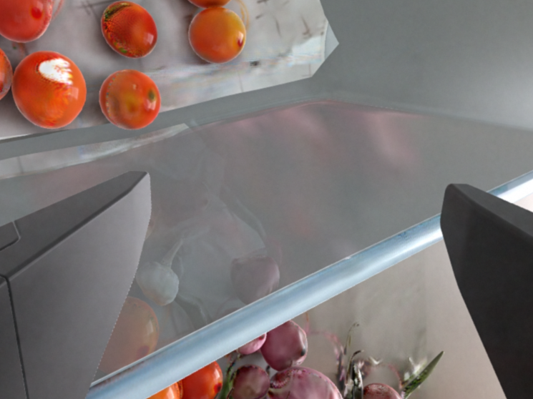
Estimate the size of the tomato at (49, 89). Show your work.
Physical span ≈ 5.1 cm
Endpoints: (21, 61), (76, 116)
Apparent span = sqrt((76 - 21)^2 + (116 - 61)^2) = 78 px
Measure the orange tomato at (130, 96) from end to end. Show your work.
Physical span ≈ 4.6 cm
Endpoints: (130, 69), (130, 130)
Apparent span = 130 - 69 = 61 px
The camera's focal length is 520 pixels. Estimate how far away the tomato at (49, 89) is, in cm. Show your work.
Depth = focal length * physical span / apparent span = 520 * 5.1 / 78 = 34.0 cm
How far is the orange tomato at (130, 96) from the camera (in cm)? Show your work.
Depth = focal length * physical span / apparent span = 520 * 4.6 / 61 = 39.2 cm
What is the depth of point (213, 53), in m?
0.439
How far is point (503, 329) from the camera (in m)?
0.085
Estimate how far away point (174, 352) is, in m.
0.156
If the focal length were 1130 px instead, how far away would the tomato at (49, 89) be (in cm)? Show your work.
Depth = focal length * physical span / apparent span = 1130 * 5.1 / 78 = 73.9 cm
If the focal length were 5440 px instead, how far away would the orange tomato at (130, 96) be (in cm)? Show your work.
Depth = focal length * physical span / apparent span = 5440 * 4.6 / 61 = 410.2 cm
